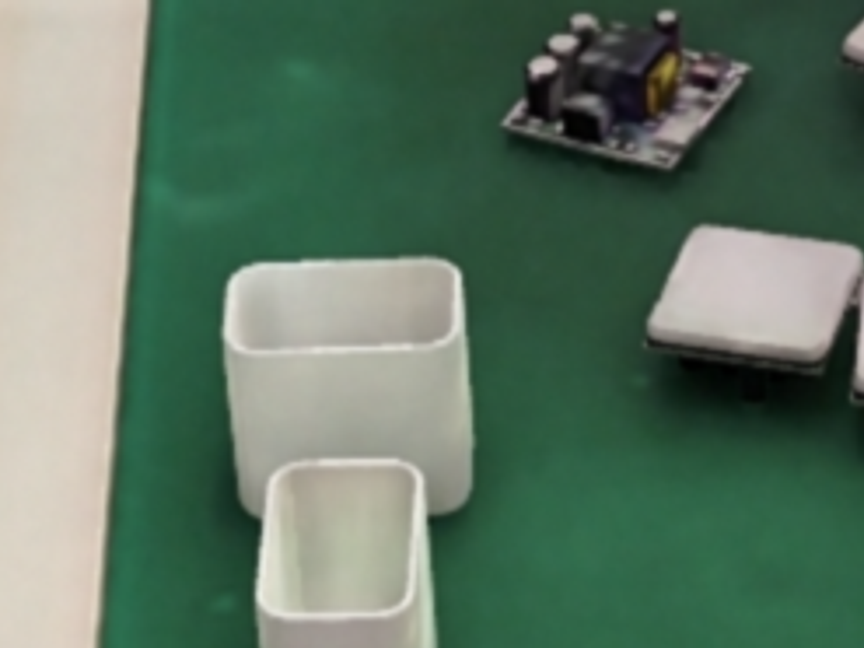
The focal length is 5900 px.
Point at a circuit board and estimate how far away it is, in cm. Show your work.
Location: (589, 89)
Edge pixels: (538, 58), (723, 105)
Size in the image = √((723 − 538)² + (105 − 58)²) = 191 px
True size ≈ 4.0 cm
Distance = focal length × true size / size in the image = 5900 × 4.0 / 191 = 123.6 cm
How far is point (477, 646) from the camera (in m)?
1.119
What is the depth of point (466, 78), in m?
1.261
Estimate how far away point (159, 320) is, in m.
1.204
